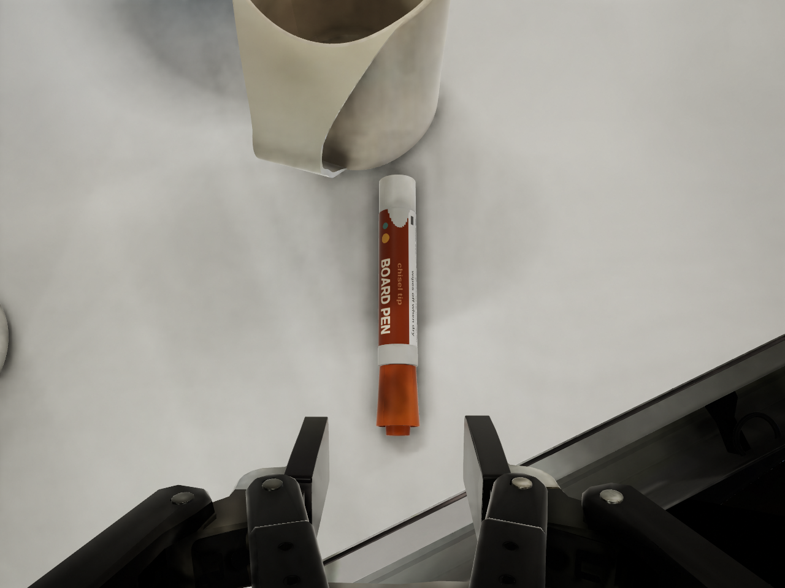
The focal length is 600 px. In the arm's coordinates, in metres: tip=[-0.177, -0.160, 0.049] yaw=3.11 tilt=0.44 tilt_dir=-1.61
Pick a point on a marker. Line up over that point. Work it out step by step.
Marker: at (397, 322)
Where the gripper would land: (395, 440)
Offset right in the image ≈ 0.001 m
Offset up in the image ≈ 0.051 m
Image right, in the arm's axes = (cos(yaw), sin(yaw)) = (cos(3.11), sin(3.11)) = (-1.000, 0.032)
Image up, in the arm's axes = (-sin(yaw), cos(yaw)) = (-0.032, -1.000)
Move = offset right · image right + offset up · image up = 0.001 · (-1.000, 0.032) + 0.051 · (-0.032, -1.000) = (-0.003, -0.051) m
New position = tip + move = (-0.177, -0.160) + (-0.003, -0.051) = (-0.180, -0.211) m
Distance to move = √((-0.003)² + (-0.051)²) = 0.051 m
Lined up before the move (within 0.02 m)? 0.051 ≥ 0.02, so no
